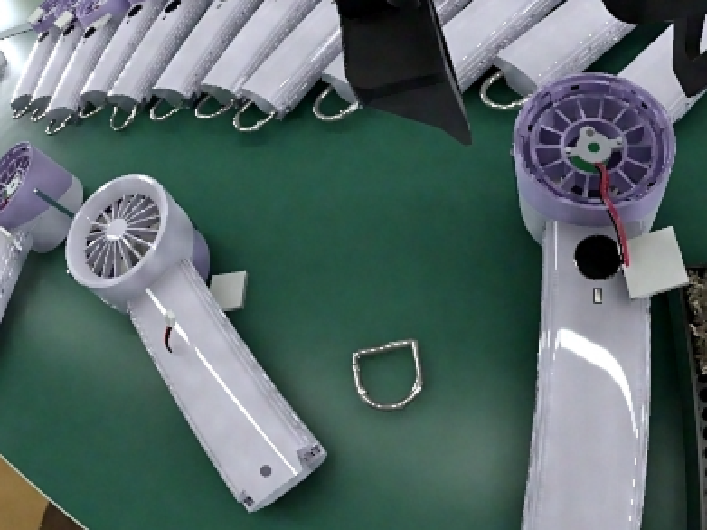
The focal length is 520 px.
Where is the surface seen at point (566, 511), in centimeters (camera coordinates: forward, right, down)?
(14.3, 6.6, 8.0)

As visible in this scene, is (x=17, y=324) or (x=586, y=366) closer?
(x=586, y=366)

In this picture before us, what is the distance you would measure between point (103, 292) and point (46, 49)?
42.8 cm

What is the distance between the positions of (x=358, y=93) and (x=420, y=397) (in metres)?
0.141

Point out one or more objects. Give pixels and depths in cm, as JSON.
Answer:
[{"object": "white fan cover shell", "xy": [199, 386], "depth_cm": 20.4}]

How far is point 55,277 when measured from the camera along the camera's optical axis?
1.041 ft

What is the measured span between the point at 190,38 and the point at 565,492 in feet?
1.245

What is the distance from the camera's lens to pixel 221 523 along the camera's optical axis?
20.3cm

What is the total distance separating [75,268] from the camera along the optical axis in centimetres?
22.9

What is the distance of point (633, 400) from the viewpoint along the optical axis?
0.490ft

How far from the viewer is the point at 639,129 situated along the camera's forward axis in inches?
6.90

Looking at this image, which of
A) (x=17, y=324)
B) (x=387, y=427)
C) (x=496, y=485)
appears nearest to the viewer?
(x=496, y=485)

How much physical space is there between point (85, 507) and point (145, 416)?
0.062 m

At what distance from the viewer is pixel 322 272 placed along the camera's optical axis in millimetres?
251

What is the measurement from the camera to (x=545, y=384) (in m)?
0.165

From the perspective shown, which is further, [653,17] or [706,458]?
[706,458]

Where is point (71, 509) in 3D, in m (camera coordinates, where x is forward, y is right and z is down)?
(0.226, -0.148, 0.132)

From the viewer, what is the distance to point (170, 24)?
38.3 centimetres
